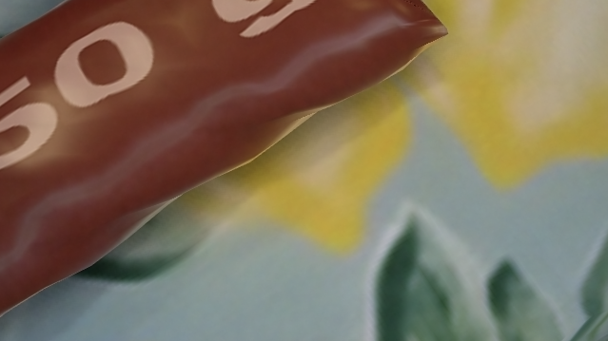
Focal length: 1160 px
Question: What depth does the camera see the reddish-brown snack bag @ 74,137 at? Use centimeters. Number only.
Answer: 22.7

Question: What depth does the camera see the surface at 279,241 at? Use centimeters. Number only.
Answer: 25.3

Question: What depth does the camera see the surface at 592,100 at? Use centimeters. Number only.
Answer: 27.5

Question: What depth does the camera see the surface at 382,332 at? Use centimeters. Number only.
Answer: 24.8

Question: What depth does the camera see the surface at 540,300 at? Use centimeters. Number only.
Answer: 25.5

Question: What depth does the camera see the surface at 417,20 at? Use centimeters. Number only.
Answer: 25.5

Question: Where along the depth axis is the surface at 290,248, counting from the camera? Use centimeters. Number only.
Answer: 25.3

